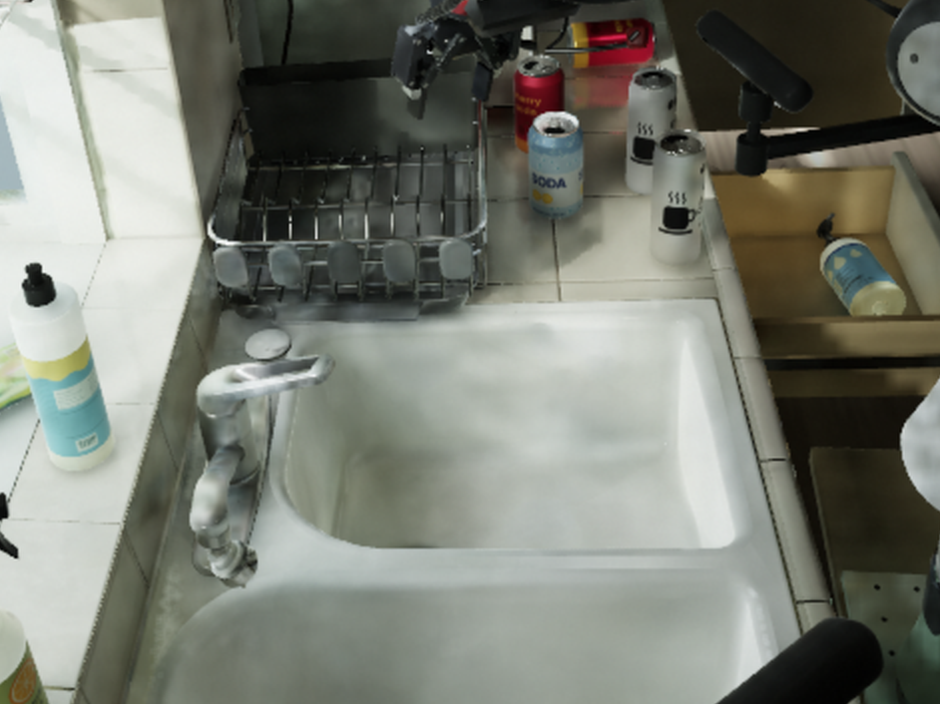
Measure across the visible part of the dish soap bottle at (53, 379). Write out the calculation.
Physical size ≈ 5.8 cm
Opposite edges: (30, 386), (95, 368)
Apparent size = sqrt((95 - 30)^2 + (386 - 368)^2) = 67 px
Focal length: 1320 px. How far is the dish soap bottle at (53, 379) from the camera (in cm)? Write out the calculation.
Depth = focal length * physical size / apparent size = 1320 * 5.8 / 67 = 114.3 cm
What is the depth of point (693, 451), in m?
1.429
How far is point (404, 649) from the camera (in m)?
1.226
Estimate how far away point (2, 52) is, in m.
1.387
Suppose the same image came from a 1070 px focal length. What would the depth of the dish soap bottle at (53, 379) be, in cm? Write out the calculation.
Depth = focal length * physical size / apparent size = 1070 * 5.8 / 67 = 92.6 cm
